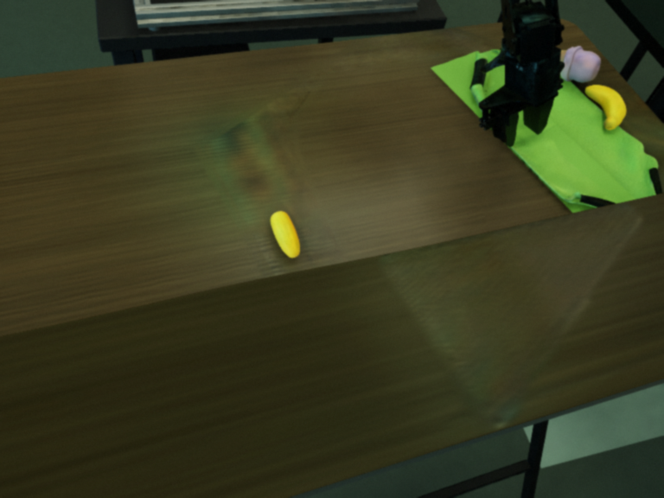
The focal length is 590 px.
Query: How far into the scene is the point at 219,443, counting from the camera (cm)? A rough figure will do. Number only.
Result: 30
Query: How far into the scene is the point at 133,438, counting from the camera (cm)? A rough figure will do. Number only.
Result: 30
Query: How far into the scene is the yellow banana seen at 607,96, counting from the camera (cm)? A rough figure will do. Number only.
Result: 68
